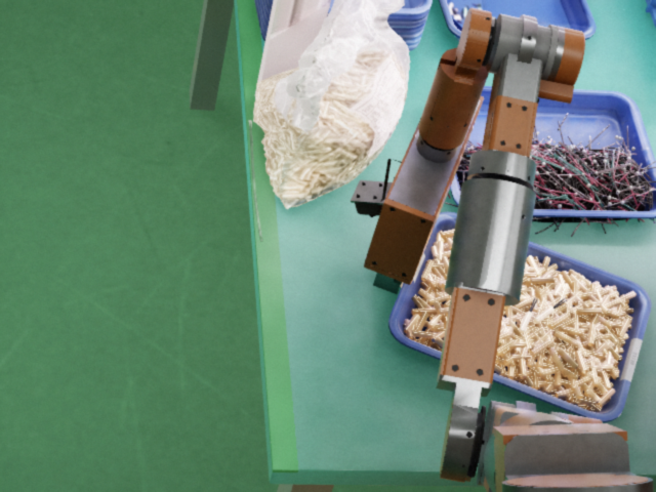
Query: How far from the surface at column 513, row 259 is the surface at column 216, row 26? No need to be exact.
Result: Straight line: 1.3 m.
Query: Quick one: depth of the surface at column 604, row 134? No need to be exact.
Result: That's 1.6 m.
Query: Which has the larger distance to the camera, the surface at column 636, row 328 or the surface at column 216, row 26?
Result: I'd go with the surface at column 216, row 26.
